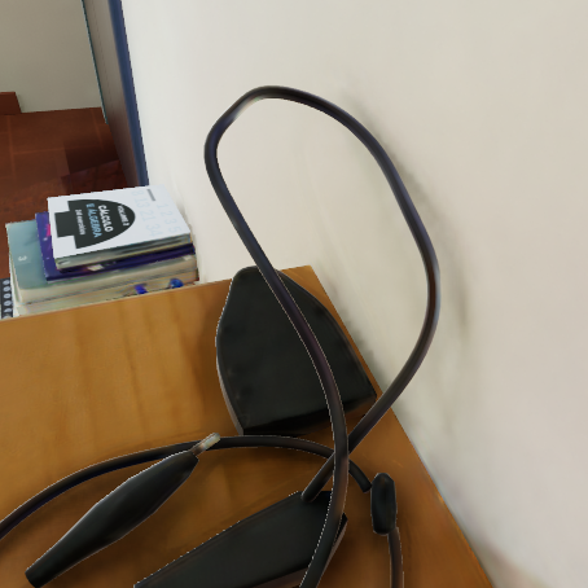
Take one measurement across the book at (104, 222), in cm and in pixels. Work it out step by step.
Real size ≈ 14.6 cm
Opposite edges: (52, 233), (177, 208)
Size in pixels = √((177 - 52)² + (233 - 208)²) = 127 px
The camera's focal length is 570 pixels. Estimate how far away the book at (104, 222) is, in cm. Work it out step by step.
Distance = focal length × real size / size in pixels = 570 × 14.6 / 127 = 65.5 cm
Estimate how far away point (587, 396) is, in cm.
14.5
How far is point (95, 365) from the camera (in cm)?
25.5
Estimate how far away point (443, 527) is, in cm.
22.3
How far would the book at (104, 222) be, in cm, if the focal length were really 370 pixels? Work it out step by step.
Distance = focal length × real size / size in pixels = 370 × 14.6 / 127 = 42.5 cm
